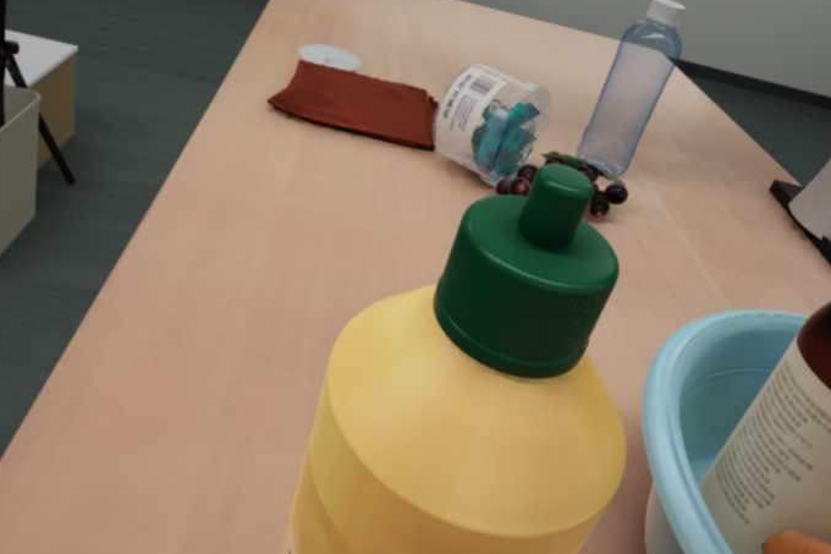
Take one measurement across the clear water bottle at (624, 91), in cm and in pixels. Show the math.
Real size: about 5.4 cm
Edge pixels: (605, 82), (654, 106)
Size in the image = sqrt((654 - 605)^2 + (106 - 82)^2) = 55 px
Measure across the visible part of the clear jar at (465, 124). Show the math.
Real size: about 9.2 cm
Edge pixels: (449, 157), (494, 67)
Size in the image = sqrt((494 - 449)^2 + (157 - 67)^2) = 101 px
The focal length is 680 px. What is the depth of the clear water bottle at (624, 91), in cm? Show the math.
Distance = focal length * real size / size in the image = 680 * 5.4 / 55 = 66.8 cm
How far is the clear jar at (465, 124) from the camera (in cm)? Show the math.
Distance = focal length * real size / size in the image = 680 * 9.2 / 101 = 61.9 cm
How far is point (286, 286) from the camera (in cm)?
43.9
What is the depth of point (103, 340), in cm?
36.3
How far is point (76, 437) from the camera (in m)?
0.312
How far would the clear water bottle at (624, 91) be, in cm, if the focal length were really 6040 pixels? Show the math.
Distance = focal length * real size / size in the image = 6040 * 5.4 / 55 = 593.0 cm
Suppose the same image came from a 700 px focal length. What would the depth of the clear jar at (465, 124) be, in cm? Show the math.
Distance = focal length * real size / size in the image = 700 * 9.2 / 101 = 63.8 cm
